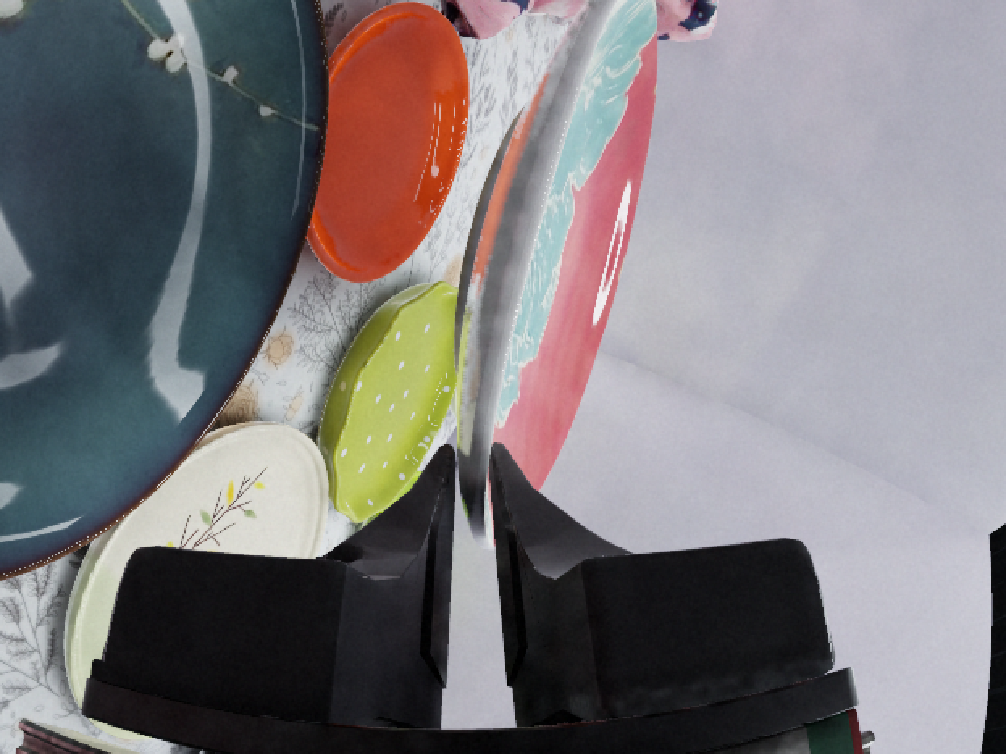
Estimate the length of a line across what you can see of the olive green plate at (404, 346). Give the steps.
Physical span ≈ 17.7 cm
Edges: (334, 507), (447, 282)
Span in the image = √((447 - 334)² + (507 - 282)²) = 252 px
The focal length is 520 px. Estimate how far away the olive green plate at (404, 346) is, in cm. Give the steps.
Depth = focal length · physical span / span in the image = 520 · 17.7 / 252 = 36.5 cm
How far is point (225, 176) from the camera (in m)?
0.154
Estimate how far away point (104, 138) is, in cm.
10.8
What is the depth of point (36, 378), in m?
0.115
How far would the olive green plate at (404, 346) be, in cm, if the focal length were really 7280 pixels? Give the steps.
Depth = focal length · physical span / span in the image = 7280 · 17.7 / 252 = 511.3 cm
